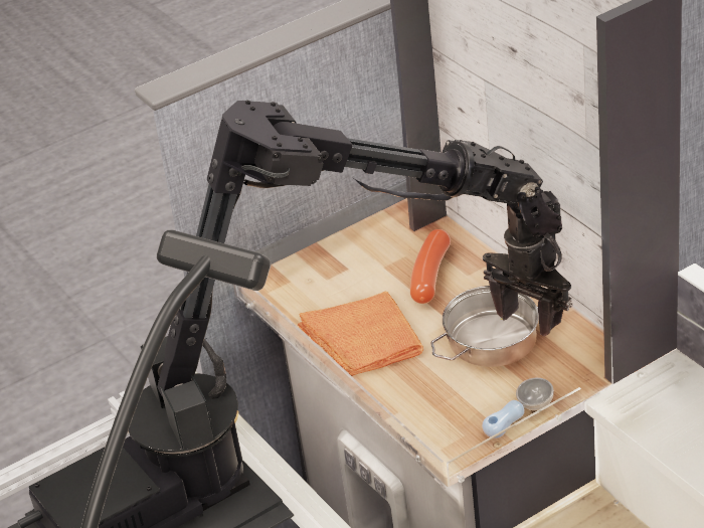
Is the red hot dog near 423,268 nearer the camera than the point at 135,462 is?
Options: Yes | No
-> No
Is the point at 273,159 nearer the camera than the orange folded cloth near 375,326 is?
Options: No | Yes
-> Yes
Is the point at 204,259 nearer the camera than the point at 107,79 is?
Options: No | Yes
-> Yes
Is the point at 38,163 nearer the camera than the point at 366,157 is?
Options: Yes | No
-> No
I'm checking: the point at 91,110 further than 2 metres from the camera?
Options: No | Yes
-> Yes
